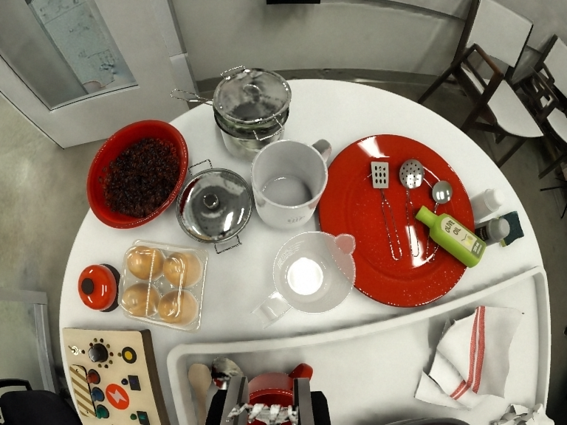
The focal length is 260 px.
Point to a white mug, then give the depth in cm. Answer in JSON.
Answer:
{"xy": [298, 183], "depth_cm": 36.3}

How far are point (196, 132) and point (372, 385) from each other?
45.4cm

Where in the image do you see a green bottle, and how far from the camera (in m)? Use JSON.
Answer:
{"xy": [471, 256], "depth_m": 0.295}

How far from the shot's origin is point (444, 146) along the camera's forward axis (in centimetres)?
40.4

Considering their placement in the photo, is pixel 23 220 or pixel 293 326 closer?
pixel 293 326

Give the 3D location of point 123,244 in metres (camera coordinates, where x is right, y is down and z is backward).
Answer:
(-0.234, 0.047, -0.333)

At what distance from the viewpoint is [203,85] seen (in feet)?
4.100

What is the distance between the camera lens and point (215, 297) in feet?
1.047

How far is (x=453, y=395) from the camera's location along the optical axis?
26.1 cm

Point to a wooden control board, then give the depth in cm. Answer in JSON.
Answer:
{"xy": [119, 384], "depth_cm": 24.8}

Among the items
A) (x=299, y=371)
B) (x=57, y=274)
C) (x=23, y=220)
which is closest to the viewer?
(x=299, y=371)

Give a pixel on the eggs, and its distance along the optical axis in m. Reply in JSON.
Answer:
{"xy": [178, 281], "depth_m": 0.255}

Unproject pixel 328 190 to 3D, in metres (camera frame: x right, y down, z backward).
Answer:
(0.059, -0.029, -0.344)

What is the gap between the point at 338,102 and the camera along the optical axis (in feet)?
1.373

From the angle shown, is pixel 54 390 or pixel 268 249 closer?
pixel 268 249

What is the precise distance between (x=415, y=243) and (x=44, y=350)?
1.644 metres

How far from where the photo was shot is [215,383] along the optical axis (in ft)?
0.900

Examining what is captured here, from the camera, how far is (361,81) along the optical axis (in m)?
1.371

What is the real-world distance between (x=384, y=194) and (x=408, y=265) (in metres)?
0.109

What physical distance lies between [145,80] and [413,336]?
1189mm

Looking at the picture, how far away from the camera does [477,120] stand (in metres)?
1.365

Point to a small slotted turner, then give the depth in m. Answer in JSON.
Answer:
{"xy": [377, 178], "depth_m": 0.366}
